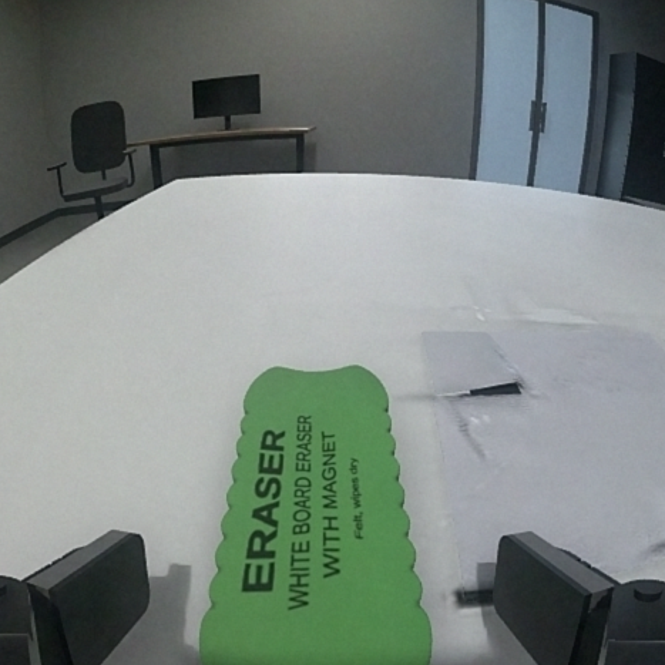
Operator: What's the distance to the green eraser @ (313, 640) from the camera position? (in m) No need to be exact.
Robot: 0.07 m
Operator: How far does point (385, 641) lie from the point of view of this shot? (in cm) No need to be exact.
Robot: 7 cm
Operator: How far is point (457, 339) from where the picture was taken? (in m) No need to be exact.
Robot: 0.21 m
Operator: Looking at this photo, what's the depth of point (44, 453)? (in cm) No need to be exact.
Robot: 14 cm
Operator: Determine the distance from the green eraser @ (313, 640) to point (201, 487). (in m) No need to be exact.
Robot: 0.07 m
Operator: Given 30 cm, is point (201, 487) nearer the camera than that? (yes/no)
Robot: Yes
